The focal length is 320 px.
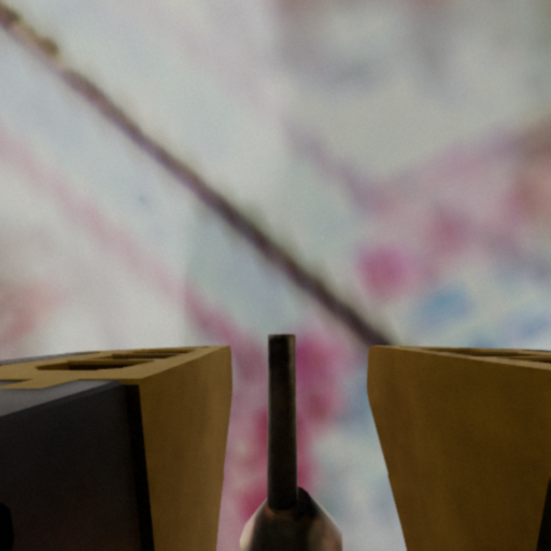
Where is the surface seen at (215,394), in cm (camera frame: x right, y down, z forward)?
(-1.1, 2.2, 6.1)

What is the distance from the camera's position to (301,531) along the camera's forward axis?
80 mm

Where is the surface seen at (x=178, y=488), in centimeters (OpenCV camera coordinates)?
(-1.0, 2.3, 3.5)

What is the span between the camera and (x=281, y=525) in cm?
8.1

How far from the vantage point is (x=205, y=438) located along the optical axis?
49 millimetres

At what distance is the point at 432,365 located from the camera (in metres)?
0.049

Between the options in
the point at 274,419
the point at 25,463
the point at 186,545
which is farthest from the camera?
the point at 274,419

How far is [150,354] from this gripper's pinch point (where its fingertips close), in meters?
0.045

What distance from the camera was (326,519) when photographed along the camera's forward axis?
3.43 inches

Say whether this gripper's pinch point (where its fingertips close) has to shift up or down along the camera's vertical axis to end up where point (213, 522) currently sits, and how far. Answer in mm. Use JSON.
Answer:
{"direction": "down", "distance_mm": 20}

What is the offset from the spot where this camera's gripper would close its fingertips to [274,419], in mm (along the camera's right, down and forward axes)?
(-7, 16, 2)

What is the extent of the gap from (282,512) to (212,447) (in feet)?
0.142

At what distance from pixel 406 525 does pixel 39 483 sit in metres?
0.067

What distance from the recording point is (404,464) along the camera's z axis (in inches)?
2.41

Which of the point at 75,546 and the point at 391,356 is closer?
the point at 75,546

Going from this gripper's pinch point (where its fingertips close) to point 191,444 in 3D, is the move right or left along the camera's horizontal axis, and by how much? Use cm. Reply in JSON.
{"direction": "left", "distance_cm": 1.7}

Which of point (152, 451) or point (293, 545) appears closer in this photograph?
point (152, 451)

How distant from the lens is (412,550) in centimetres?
5.7

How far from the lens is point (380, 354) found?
7.6 centimetres

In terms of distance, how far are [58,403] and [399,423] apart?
62mm

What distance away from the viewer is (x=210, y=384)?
55mm

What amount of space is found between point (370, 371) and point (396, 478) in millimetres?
25

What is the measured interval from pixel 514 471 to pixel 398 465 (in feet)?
0.122

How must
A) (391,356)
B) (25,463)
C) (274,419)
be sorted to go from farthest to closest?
(274,419) → (391,356) → (25,463)

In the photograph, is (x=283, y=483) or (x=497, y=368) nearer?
(x=497, y=368)

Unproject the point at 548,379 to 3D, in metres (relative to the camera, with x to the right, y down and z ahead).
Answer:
(0.023, 0.009, 0.028)
